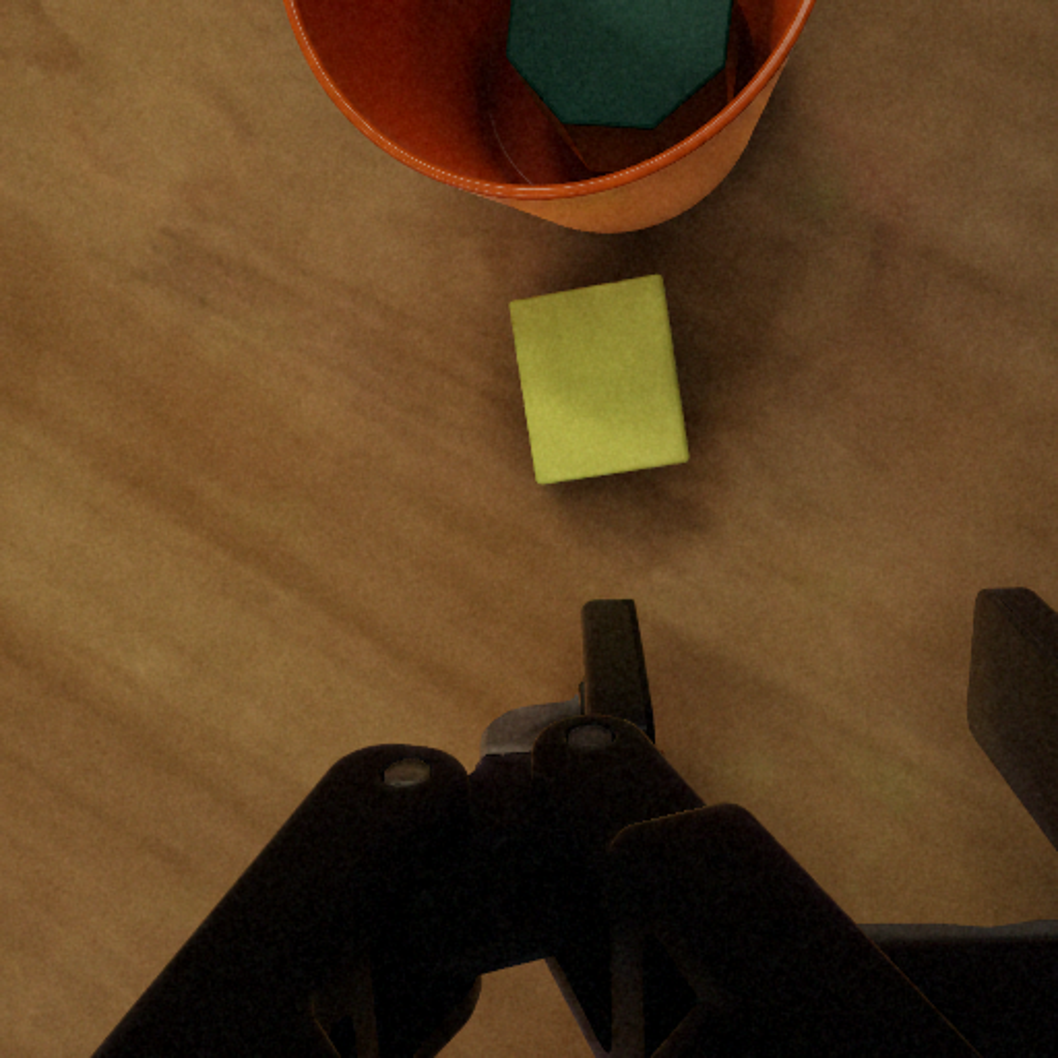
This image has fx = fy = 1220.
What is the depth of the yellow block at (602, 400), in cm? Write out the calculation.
Real size ≈ 3.4 cm
Endpoints: (585, 287), (613, 472)
Size in the image = √((613 − 585)² + (472 − 287)²) = 187 px
Depth = focal length × real size / size in the image = 1220 × 3.4 / 187 = 22.2 cm
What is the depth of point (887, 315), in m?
0.239
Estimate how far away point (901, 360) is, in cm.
23.9
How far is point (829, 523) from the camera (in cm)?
24.3
